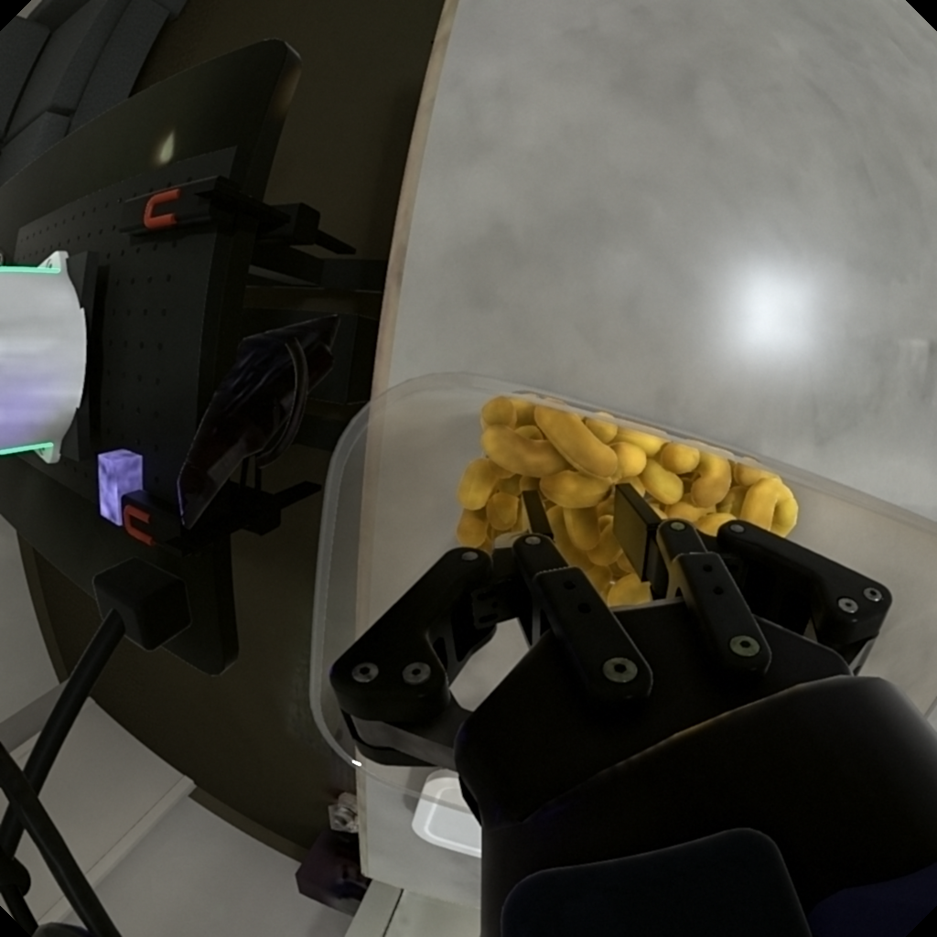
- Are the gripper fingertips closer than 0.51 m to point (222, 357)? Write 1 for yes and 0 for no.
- 1
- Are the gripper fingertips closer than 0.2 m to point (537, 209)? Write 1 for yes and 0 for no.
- 1
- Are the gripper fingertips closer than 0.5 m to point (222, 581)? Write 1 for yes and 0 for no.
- 1
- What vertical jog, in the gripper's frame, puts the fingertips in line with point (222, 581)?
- down 0.123 m
